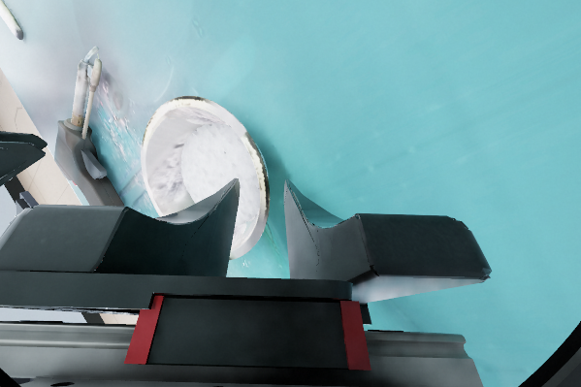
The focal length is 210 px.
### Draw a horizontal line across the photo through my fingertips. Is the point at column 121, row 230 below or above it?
below

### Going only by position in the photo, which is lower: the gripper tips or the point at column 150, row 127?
the gripper tips

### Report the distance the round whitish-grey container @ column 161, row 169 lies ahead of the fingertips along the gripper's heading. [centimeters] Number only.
4

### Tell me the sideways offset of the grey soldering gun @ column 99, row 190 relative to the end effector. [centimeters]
left 22

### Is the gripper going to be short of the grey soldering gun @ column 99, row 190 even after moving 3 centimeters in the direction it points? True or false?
true

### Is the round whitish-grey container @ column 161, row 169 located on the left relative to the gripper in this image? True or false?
true

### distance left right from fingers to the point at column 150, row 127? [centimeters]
left 10

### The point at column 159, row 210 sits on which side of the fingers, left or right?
left

